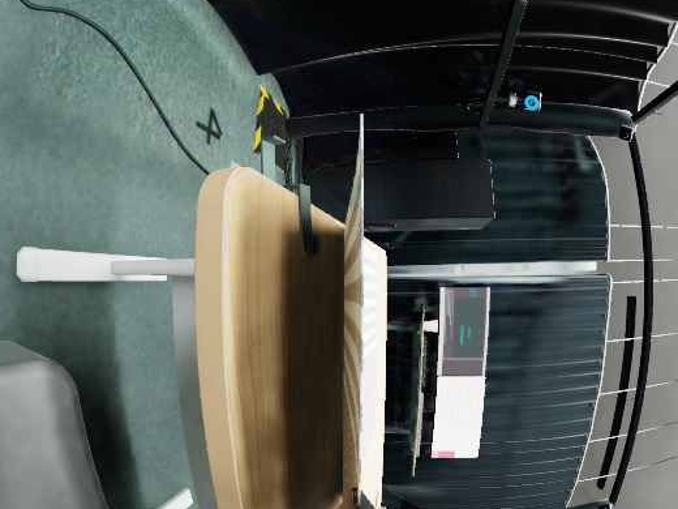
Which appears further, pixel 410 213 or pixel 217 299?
pixel 410 213

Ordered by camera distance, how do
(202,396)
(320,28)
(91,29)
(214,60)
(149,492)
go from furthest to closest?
1. (320,28)
2. (214,60)
3. (149,492)
4. (91,29)
5. (202,396)

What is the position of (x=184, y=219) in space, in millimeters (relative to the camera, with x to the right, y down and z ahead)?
(-478, -109, 961)

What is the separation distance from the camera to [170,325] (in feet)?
2.88

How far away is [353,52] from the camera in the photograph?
1.28 meters

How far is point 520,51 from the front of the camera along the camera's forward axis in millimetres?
1241

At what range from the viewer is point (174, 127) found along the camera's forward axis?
88.8 centimetres

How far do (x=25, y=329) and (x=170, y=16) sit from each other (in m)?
0.96

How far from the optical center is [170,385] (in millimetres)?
847

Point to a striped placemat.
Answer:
(365, 338)

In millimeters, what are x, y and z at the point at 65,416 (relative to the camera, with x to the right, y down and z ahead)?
(-370, 215, 308)

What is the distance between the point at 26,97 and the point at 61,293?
1.365 feet

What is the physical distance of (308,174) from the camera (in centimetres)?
192.2

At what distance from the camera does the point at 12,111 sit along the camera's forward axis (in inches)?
15.11

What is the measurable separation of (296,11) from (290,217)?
1273 mm

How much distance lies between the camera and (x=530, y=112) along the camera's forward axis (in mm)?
1365

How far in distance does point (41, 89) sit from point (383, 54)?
4.610 ft

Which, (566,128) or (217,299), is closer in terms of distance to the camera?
(217,299)
